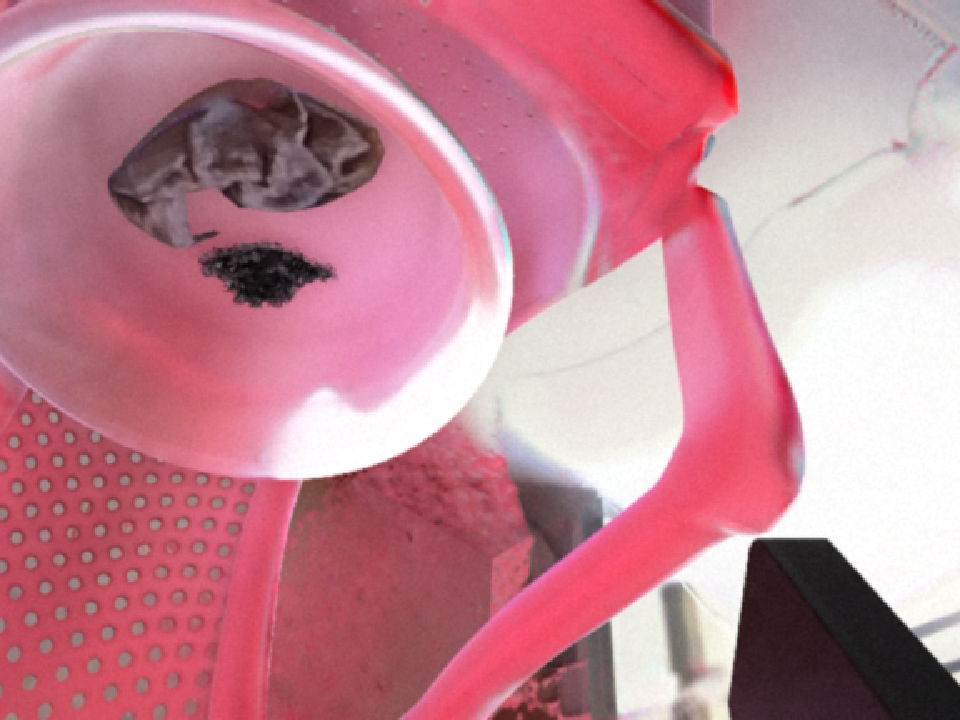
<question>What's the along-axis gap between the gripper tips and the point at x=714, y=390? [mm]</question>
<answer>325 mm</answer>
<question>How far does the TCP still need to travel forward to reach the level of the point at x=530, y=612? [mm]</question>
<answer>348 mm</answer>
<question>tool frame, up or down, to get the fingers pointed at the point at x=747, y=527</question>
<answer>Down</answer>
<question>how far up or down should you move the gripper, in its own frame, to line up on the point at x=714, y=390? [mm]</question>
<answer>Down 96 mm</answer>
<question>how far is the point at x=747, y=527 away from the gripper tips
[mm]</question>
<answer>361 mm</answer>
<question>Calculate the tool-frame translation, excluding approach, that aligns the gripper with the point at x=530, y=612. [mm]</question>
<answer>Right 86 mm; down 237 mm</answer>
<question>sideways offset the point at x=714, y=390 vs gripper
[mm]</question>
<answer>Right 166 mm</answer>
